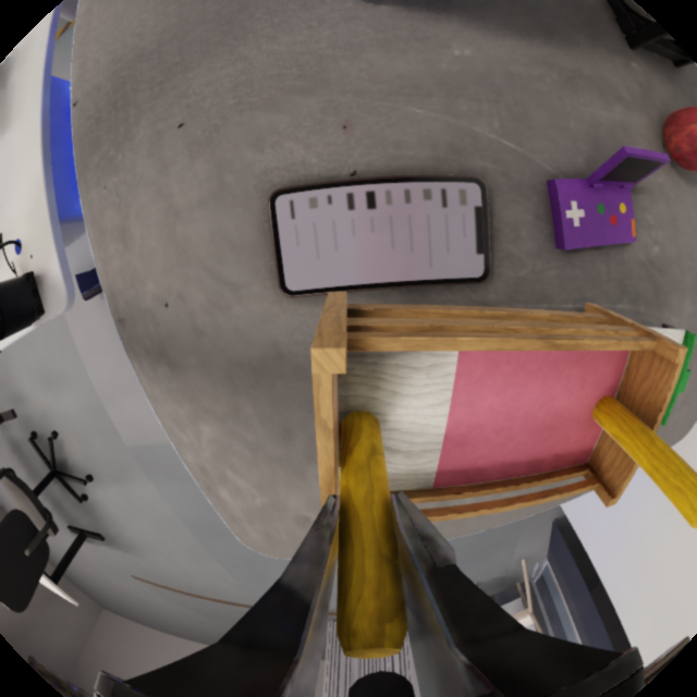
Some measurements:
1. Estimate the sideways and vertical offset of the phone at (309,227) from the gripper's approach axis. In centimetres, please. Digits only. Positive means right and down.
-3, -9
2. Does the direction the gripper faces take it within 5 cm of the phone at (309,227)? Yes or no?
No
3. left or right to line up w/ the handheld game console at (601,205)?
right
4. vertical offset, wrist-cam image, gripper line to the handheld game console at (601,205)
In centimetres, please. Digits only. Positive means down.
-13
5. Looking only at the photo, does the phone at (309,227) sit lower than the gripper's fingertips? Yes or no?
No
